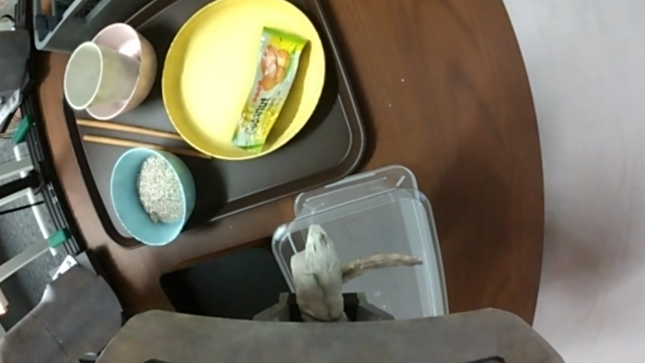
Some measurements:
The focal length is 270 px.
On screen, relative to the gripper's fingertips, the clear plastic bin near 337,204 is higher.
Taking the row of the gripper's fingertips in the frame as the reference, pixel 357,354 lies below it.
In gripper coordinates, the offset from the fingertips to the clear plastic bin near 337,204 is 1.4 cm right, 5.0 cm up and 8.6 cm forward.
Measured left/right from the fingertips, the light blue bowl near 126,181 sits 25.3 cm left.
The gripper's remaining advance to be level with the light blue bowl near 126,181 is 13.8 cm.
